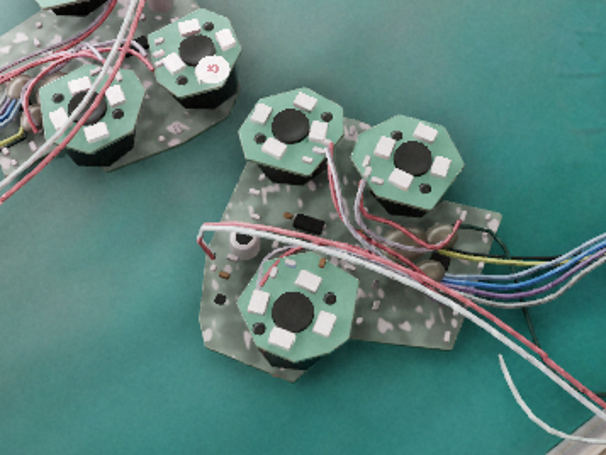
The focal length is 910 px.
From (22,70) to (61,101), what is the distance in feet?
0.055

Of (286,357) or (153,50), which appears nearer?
(286,357)

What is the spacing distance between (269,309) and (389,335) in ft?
0.081

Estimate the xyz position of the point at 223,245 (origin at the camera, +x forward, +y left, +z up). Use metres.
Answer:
(0.180, 0.016, -0.003)

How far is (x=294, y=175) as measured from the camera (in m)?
0.182

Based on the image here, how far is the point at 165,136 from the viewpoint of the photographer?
0.623ft

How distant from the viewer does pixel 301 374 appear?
6.68 inches

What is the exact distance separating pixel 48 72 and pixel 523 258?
10.5 centimetres

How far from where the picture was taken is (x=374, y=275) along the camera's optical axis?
17.7 cm

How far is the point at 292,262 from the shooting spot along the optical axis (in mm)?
167

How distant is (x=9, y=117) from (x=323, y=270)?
75mm

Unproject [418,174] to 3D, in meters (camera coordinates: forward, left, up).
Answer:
(0.173, -0.022, 0.010)

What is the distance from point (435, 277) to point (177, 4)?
3.37 inches

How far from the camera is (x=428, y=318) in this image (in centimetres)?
17.4

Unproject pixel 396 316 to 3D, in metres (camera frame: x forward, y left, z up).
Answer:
(0.174, -0.018, -0.017)

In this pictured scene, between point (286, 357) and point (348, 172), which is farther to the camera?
point (348, 172)

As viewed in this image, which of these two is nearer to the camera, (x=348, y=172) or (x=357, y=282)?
(x=357, y=282)

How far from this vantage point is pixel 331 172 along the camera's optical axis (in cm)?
17.5

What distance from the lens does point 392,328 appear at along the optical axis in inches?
6.81

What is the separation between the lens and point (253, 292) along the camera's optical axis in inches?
6.45

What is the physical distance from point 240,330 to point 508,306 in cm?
5.1
